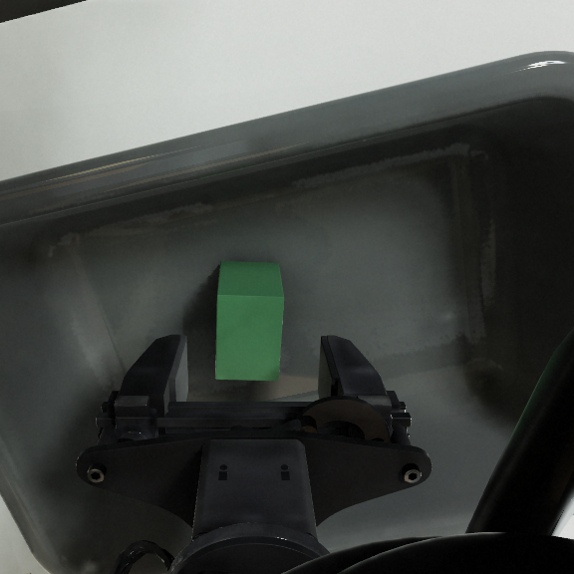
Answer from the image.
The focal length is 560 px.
width of the green block at (x=240, y=321) in scene ... 2.6 centimetres.
real length of the green block at (x=240, y=321) ... 5.1 centimetres.
